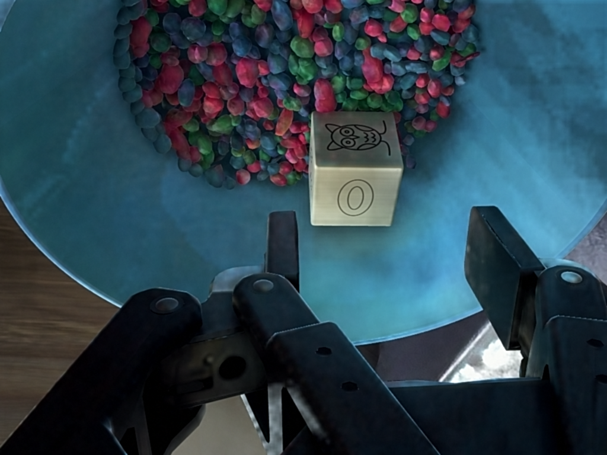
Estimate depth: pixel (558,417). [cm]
8.9
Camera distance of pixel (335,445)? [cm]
8.0
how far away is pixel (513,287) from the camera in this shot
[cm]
13.8
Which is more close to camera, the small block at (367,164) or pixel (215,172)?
small block at (367,164)
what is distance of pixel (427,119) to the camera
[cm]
23.8
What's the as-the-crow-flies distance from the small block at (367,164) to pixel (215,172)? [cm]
6.5
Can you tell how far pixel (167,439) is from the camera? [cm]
11.7
